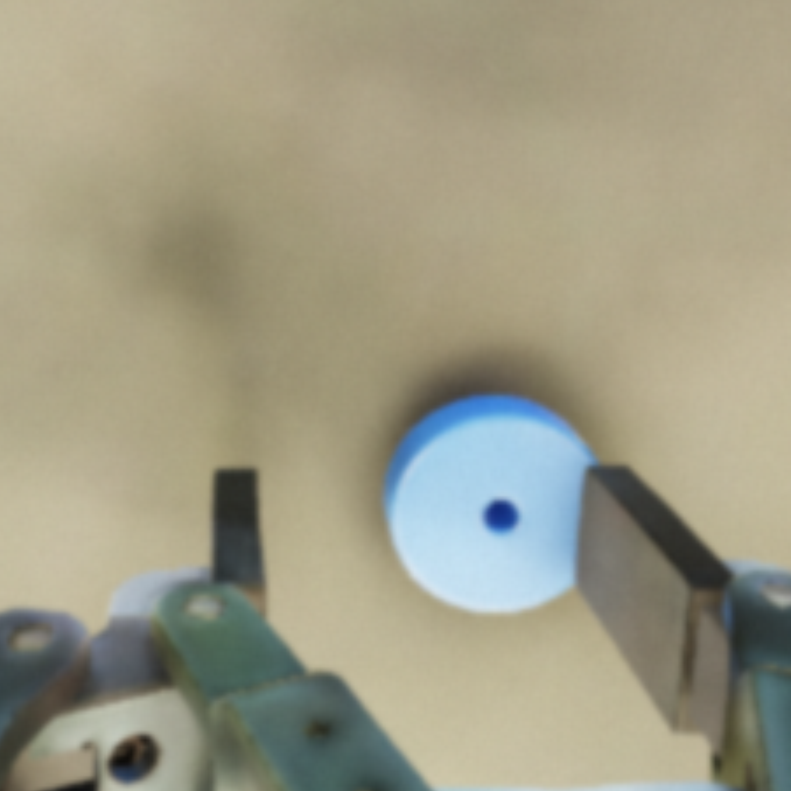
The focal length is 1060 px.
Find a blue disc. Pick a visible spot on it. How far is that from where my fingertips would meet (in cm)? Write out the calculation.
Where the fingertips would meet: pixel (416, 514), depth ≈ 16.9 cm
Blue disc: pixel (537, 495), depth ≈ 16.9 cm
Ahead = object depth - fingertip depth = 16.9 - 16.9 = 0.0 cm
Right of the fingertips ≈ 1.9 cm
Down from the fingertips ≈ -0.3 cm
Total distance = √(ahead² + right² + down²) = √(0.0² + 1.9² + (-0.3)²) = 1.9 cm
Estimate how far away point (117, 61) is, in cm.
16.3
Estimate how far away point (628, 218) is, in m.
0.171
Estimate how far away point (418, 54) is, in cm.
16.4
